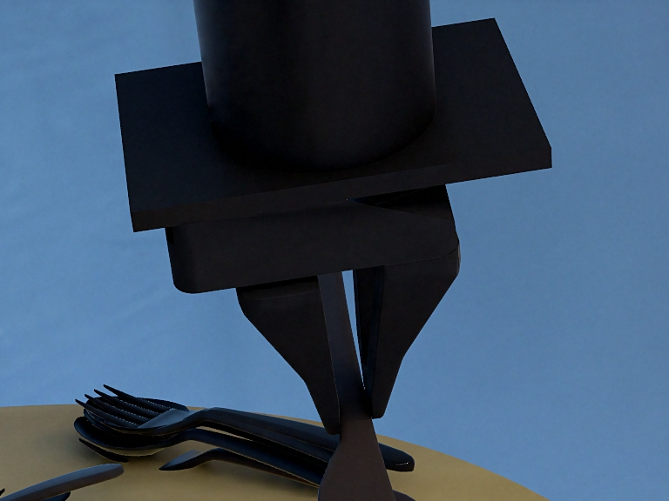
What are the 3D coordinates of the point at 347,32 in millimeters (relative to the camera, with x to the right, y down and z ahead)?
(3, -50, 457)

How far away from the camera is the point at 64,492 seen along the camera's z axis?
682 millimetres

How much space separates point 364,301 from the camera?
1.810 feet

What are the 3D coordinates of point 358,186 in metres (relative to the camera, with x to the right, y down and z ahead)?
(0.006, -0.015, 0.477)

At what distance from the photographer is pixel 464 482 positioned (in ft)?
2.31

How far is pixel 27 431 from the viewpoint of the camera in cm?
80.3

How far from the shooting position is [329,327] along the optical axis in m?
0.59

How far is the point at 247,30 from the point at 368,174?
4.6cm

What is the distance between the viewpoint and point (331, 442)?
70.2 cm

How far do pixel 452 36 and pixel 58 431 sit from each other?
33.4 cm

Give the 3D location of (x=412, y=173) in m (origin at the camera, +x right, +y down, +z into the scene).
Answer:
(0.019, -0.018, 0.477)

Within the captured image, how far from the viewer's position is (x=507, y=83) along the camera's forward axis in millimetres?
504

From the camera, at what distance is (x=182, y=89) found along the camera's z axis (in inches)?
20.29

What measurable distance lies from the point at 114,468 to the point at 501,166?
0.879ft

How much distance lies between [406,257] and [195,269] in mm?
52

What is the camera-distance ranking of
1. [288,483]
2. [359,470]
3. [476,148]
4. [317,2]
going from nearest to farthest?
1. [317,2]
2. [476,148]
3. [359,470]
4. [288,483]

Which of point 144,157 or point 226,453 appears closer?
point 144,157

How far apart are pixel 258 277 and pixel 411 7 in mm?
77

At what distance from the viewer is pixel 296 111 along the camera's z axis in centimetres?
46.9

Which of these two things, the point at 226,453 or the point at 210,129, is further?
the point at 226,453

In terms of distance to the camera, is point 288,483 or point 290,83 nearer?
point 290,83

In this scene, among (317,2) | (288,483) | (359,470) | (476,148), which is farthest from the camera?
(288,483)
